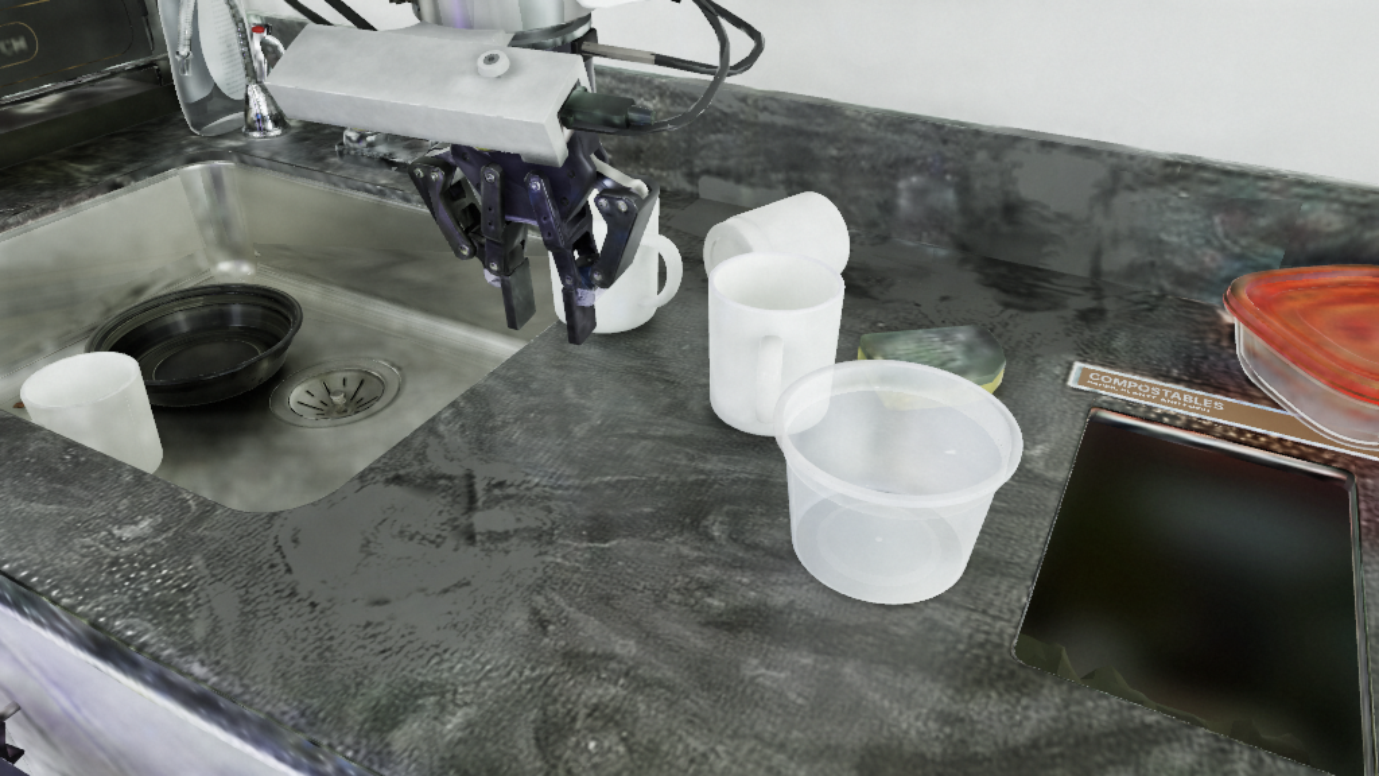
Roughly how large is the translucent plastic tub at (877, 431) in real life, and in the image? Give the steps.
Physical span: about 12.7 cm
Edge pixels: (897, 361), (897, 603)
Apparent span = 603 - 361 = 242 px
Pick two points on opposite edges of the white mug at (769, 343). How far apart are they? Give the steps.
Physical span: about 7.4 cm
Edge pixels: (710, 343), (837, 343)
Apparent span = 837 - 710 = 127 px
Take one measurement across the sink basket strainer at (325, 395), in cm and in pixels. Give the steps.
Physical span: about 8.5 cm
Edge pixels: (288, 403), (383, 384)
Apparent span = sqrt((383 - 288)^2 + (403 - 384)^2) = 97 px
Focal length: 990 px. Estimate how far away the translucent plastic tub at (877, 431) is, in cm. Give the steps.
Distance = focal length * physical span / apparent span = 990 * 12.7 / 242 = 52.0 cm
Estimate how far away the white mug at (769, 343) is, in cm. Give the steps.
Distance = focal length * physical span / apparent span = 990 * 7.4 / 127 = 57.7 cm
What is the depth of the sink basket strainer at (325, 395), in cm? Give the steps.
Distance = focal length * physical span / apparent span = 990 * 8.5 / 97 = 86.8 cm
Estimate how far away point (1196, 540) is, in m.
0.81
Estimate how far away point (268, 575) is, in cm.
49.4
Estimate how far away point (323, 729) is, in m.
0.42
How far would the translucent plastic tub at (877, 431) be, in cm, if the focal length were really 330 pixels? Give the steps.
Distance = focal length * physical span / apparent span = 330 * 12.7 / 242 = 17.3 cm
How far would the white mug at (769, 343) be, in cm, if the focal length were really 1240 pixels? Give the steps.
Distance = focal length * physical span / apparent span = 1240 * 7.4 / 127 = 72.3 cm
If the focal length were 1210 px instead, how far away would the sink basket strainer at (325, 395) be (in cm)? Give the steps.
Distance = focal length * physical span / apparent span = 1210 * 8.5 / 97 = 106.0 cm
